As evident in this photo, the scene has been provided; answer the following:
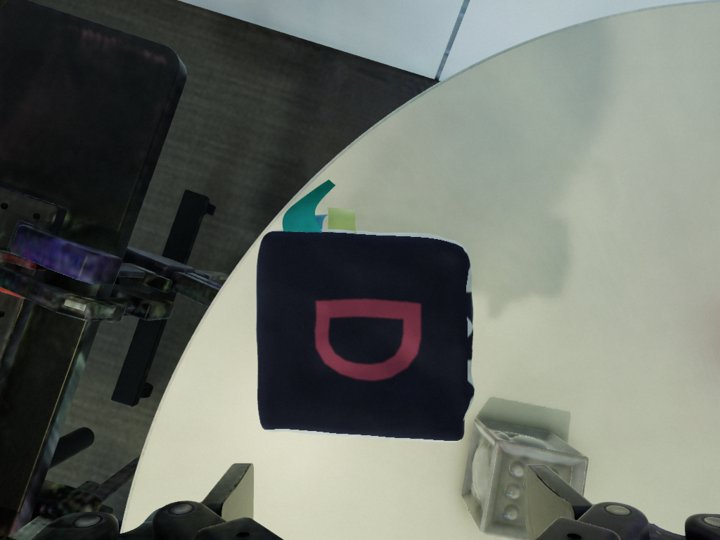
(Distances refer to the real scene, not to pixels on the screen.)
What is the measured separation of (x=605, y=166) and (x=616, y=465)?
20.8 centimetres

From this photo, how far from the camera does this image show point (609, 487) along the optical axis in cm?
34.3

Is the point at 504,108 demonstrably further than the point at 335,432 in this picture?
Yes

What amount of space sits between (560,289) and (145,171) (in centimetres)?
32.6

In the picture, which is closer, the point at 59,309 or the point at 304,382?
the point at 304,382

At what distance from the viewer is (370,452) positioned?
0.342 meters

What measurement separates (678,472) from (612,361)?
0.289 ft

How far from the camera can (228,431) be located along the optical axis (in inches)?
13.44

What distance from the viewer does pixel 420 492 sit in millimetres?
341

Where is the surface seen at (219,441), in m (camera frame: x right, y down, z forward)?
(-0.096, 0.117, 0.341)

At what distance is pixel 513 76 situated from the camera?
356 mm

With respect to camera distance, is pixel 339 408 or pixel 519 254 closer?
pixel 339 408

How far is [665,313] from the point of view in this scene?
34.9 centimetres

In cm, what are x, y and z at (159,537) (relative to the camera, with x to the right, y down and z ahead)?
(-4.3, 5.7, 10.7)

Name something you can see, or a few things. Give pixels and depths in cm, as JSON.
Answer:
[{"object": "patterned plush cube", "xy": [318, 304], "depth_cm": 18.6}]

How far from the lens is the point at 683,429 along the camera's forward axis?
34.6 centimetres

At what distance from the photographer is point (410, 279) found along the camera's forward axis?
0.186 meters

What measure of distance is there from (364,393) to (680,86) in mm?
337
